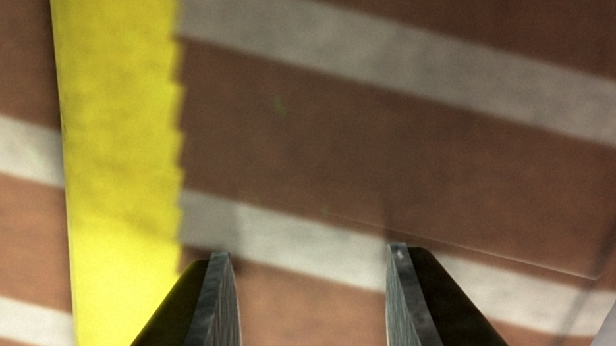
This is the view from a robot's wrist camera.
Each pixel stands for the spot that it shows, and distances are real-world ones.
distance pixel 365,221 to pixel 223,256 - 2.2 centimeters.
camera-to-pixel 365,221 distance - 10.0 centimeters.
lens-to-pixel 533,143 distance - 9.5 centimeters.
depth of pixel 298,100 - 9.3 centimeters.
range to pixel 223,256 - 8.6 centimeters.
